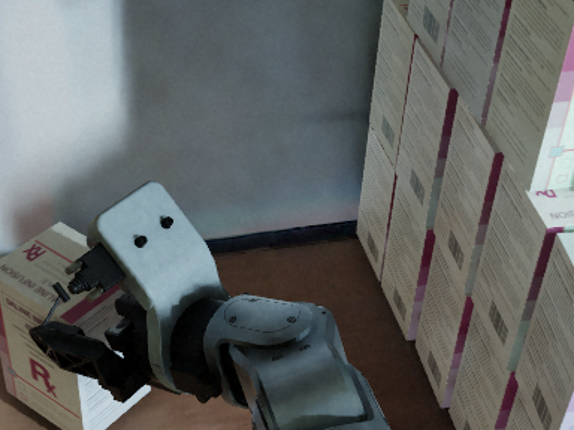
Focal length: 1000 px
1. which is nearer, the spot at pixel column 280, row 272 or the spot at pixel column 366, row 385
spot at pixel column 366, row 385
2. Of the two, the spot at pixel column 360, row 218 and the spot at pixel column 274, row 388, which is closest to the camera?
spot at pixel column 274, row 388
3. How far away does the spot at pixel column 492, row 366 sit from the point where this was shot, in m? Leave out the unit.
0.612
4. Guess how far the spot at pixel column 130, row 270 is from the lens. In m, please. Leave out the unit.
0.528
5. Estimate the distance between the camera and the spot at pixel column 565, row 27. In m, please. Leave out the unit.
0.477
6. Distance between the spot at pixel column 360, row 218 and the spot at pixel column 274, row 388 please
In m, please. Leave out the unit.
0.384
